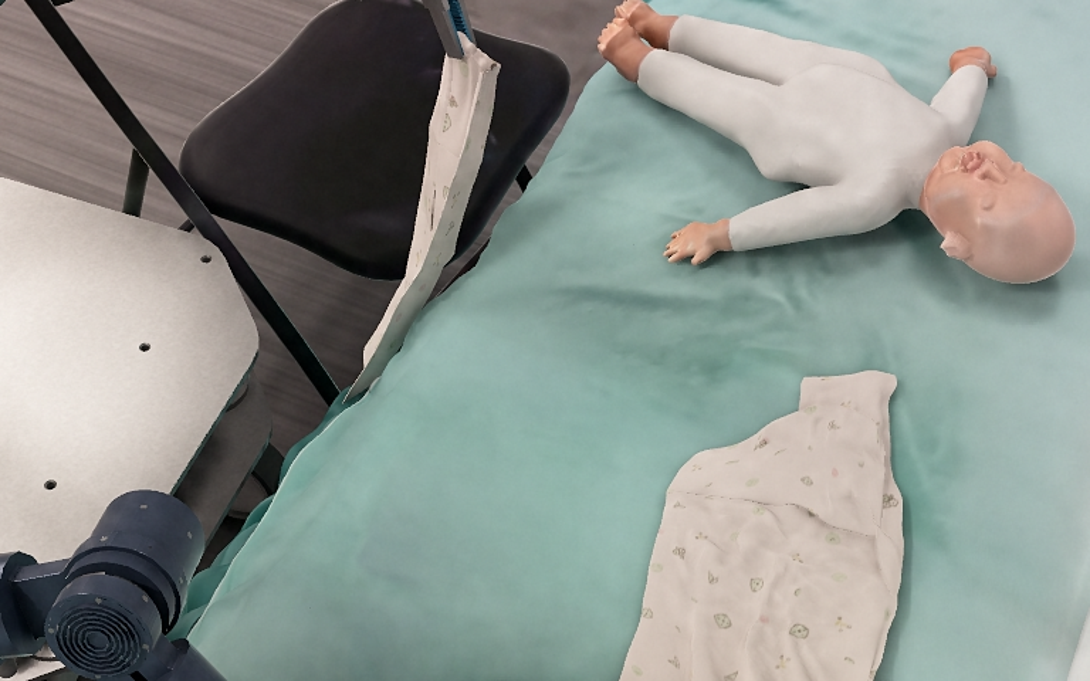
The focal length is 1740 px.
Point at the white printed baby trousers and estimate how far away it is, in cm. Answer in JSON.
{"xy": [460, 102], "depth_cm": 156.1}
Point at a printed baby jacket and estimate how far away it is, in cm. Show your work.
Position in the image: (725, 602)
Opposite edges: (660, 525), (901, 525)
Apparent span = 901 − 660 = 241 px
Physical span ≈ 19.7 cm
Depth = focal length × physical span / apparent span = 1740 × 19.7 / 241 = 142.2 cm
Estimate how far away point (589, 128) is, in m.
1.748
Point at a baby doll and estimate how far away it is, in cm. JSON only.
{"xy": [747, 73], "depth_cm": 172.3}
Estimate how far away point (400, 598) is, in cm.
138.0
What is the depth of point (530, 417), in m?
1.498
